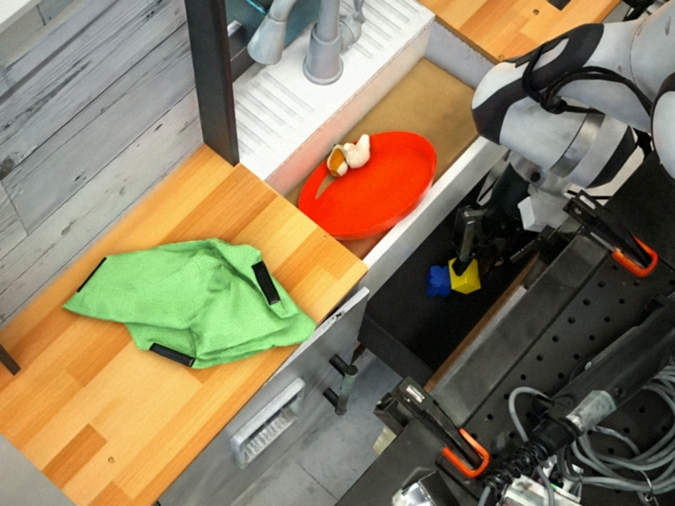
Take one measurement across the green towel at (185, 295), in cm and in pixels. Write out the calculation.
Actual size: about 14.8 cm
Endpoints: (175, 243), (199, 368)
Size in pixels = sqrt((199 - 175)^2 + (368 - 243)^2) = 127 px
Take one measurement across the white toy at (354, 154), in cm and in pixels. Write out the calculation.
Actual size: about 5.7 cm
Endpoints: (327, 164), (369, 150)
Size in pixels = sqrt((369 - 327)^2 + (164 - 150)^2) = 44 px
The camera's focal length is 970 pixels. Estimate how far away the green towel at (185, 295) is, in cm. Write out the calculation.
Depth = focal length * actual size / size in pixels = 970 * 14.8 / 127 = 113.0 cm
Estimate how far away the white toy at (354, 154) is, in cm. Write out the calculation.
Depth = focal length * actual size / size in pixels = 970 * 5.7 / 44 = 125.7 cm
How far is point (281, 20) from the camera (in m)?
1.008
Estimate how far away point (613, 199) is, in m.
1.004
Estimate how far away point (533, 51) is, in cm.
100.8
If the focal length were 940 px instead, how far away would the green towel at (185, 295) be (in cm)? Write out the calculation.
Depth = focal length * actual size / size in pixels = 940 * 14.8 / 127 = 109.5 cm
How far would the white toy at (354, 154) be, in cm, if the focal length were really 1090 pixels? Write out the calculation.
Depth = focal length * actual size / size in pixels = 1090 * 5.7 / 44 = 141.2 cm
